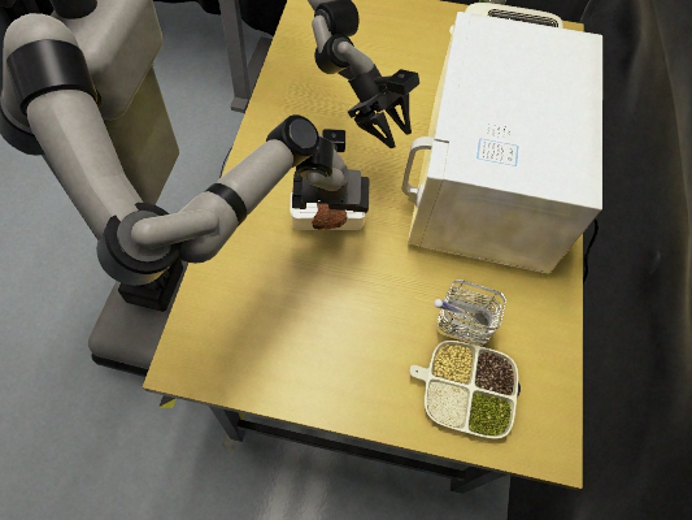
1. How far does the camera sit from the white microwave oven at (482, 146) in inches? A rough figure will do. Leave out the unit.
39
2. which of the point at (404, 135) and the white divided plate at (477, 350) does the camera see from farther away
point at (404, 135)
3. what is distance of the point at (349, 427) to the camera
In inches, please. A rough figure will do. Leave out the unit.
40
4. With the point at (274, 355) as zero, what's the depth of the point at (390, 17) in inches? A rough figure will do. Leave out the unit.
18
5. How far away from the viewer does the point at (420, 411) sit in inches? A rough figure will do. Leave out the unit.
40
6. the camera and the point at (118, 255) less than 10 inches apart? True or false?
False
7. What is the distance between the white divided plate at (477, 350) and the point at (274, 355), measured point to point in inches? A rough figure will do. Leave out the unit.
15
